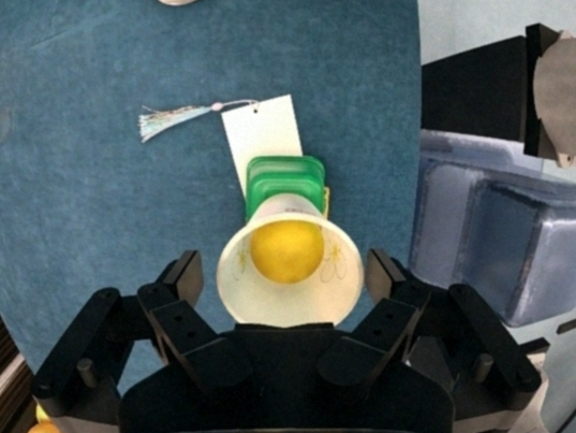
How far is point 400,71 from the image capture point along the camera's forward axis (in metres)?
0.261

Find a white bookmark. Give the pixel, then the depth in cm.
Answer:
[269,120], 27.4 cm

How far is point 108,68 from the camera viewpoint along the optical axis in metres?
0.250

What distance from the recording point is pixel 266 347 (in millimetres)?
78

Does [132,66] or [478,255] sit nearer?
[132,66]

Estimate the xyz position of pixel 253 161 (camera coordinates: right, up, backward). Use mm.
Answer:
(-31, 50, -267)

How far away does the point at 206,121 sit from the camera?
27.4cm

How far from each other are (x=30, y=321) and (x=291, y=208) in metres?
0.522

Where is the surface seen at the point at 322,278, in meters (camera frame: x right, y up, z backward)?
(0.022, -0.041, -0.192)

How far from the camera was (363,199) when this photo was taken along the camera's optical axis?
302mm

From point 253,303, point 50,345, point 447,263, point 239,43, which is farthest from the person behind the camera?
point 447,263

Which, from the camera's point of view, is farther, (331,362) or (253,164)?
(253,164)

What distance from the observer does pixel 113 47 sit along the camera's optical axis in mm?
244

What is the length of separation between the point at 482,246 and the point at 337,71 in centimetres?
38.6

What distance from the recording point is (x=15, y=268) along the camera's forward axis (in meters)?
0.324

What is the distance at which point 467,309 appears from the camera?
0.086 m

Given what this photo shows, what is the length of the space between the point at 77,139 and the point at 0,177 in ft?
0.565

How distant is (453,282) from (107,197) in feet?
1.945
